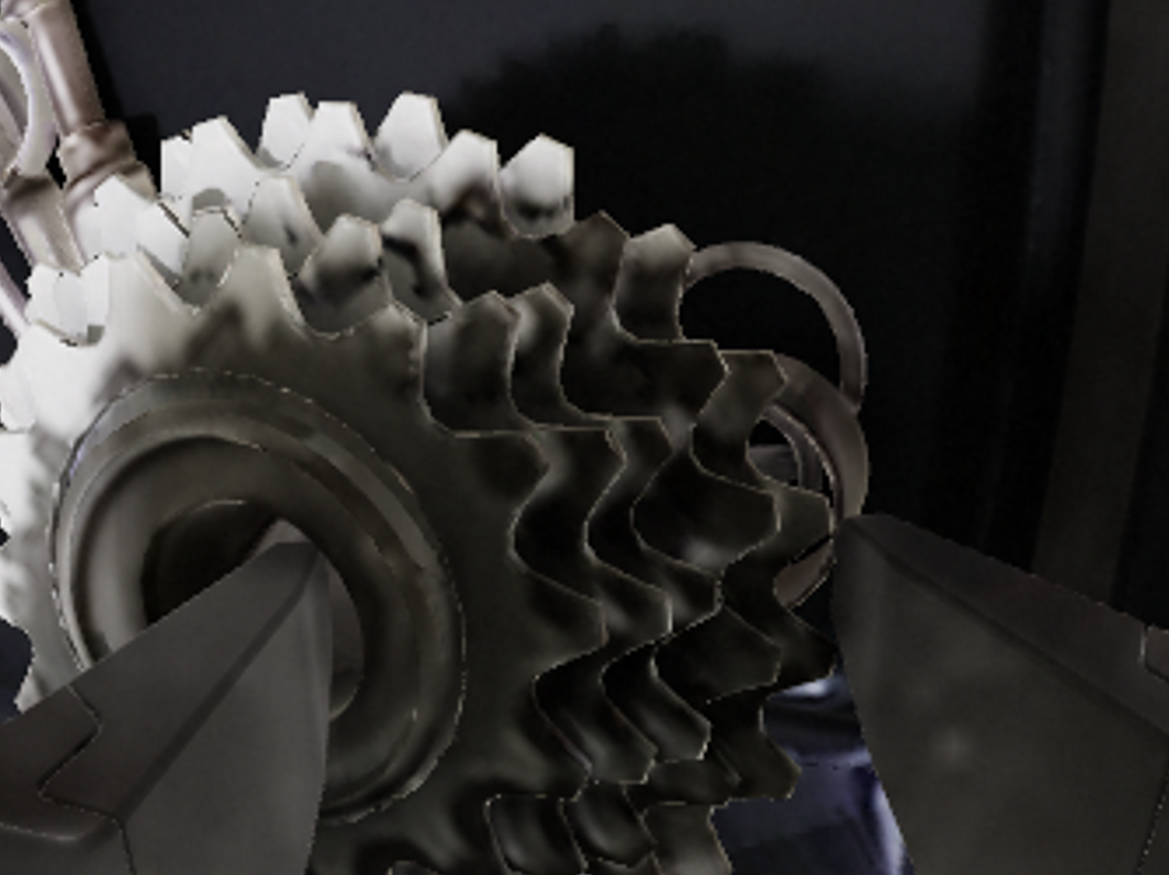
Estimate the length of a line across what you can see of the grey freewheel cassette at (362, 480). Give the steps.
Real span: about 8.0 cm
Edges: (87, 262), (761, 797)
Span in the image = sqrt((761 - 87)^2 + (797 - 262)^2) = 861 px
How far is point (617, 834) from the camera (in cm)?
11.0
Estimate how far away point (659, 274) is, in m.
0.11
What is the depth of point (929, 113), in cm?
14.9
